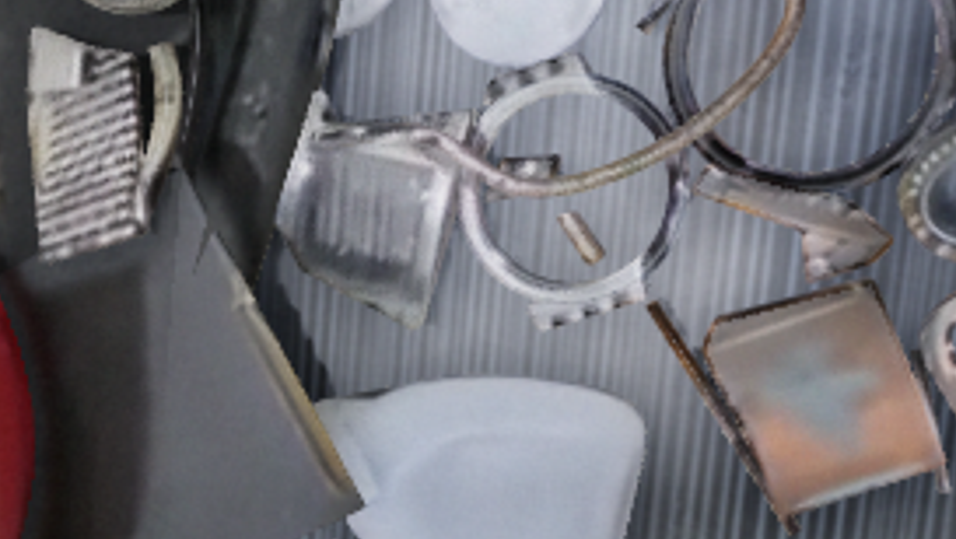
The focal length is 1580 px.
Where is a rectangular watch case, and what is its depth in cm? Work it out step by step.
Location: (856, 428)
Endpoints: (717, 419), (923, 363)
Apparent span = √((923 − 717)² + (419 − 363)²) = 213 px
Actual span ≈ 3.1 cm
Distance from the camera = focal length × actual span / apparent span = 1580 × 3.1 / 213 = 23.0 cm
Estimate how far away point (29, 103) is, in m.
0.257
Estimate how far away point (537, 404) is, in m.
0.259
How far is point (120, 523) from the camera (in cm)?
26.9
